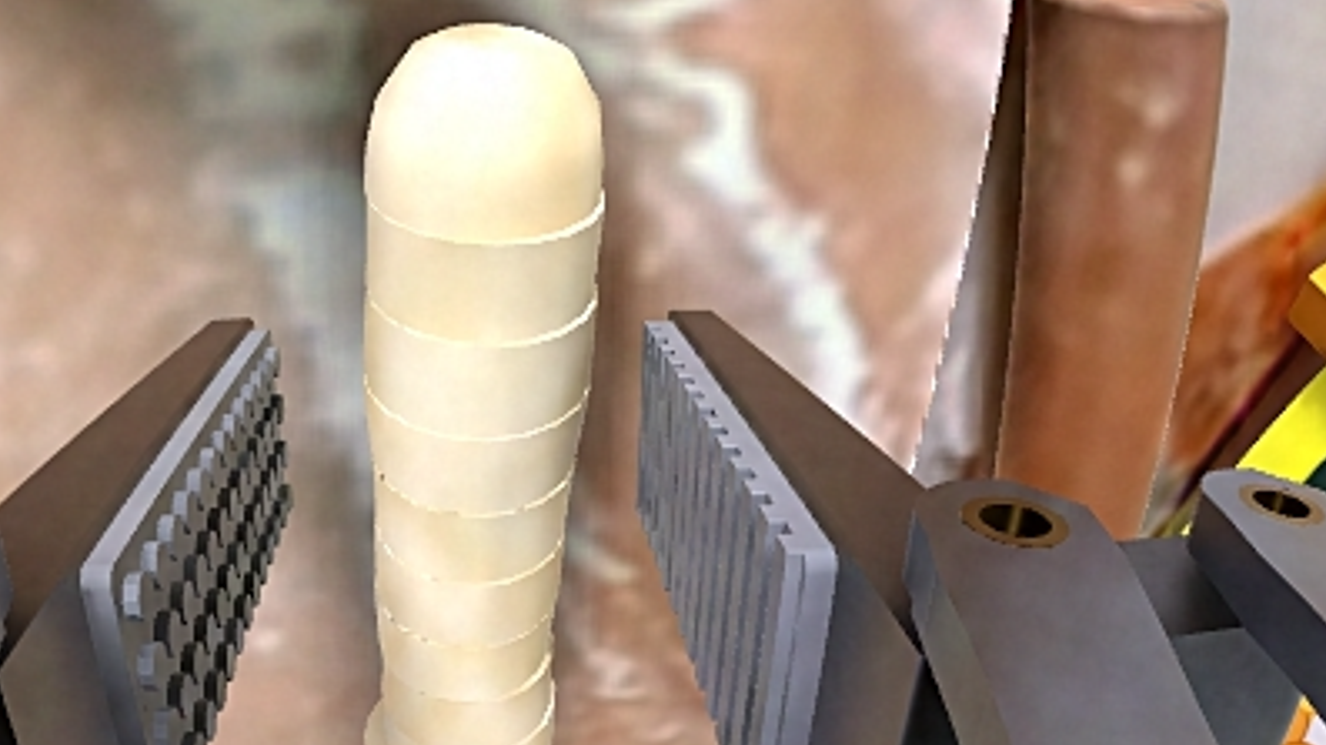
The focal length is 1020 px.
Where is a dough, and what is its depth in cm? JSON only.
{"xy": [482, 392], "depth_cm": 10.3}
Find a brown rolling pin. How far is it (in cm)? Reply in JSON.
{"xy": [1087, 315], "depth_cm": 13.1}
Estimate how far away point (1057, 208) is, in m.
0.126
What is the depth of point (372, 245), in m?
0.102
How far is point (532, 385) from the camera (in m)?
0.104
